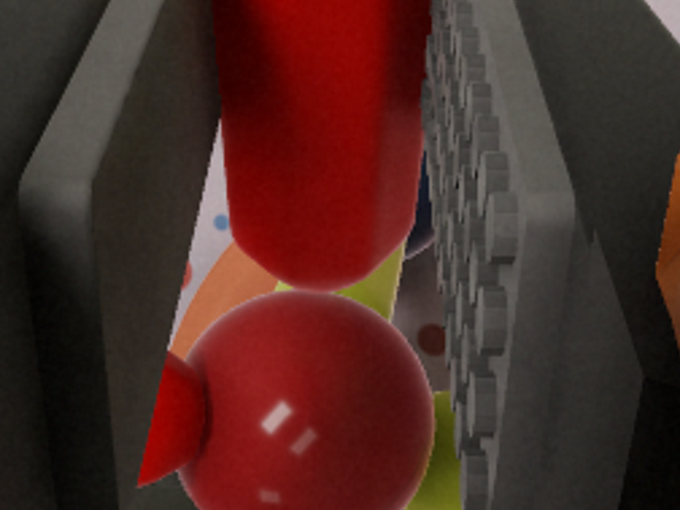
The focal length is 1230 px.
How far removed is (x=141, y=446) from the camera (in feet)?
0.213

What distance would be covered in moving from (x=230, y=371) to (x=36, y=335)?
0.095m

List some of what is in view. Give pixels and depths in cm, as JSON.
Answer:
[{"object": "magnetic building toy", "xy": [360, 411], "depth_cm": 14.6}]

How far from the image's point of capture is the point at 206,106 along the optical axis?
0.092 m

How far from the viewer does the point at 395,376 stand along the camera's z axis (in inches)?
5.92

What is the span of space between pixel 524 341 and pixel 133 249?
0.020m

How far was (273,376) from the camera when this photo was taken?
0.478 feet

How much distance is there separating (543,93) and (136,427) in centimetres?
2.6

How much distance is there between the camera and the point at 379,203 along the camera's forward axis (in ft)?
0.358

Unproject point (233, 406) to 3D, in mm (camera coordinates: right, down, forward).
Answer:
(-13, 18, 146)

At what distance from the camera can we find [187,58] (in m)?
0.080

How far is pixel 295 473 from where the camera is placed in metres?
0.144

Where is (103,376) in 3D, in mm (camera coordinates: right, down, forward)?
(-11, 5, 54)

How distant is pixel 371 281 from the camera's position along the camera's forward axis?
0.603 feet
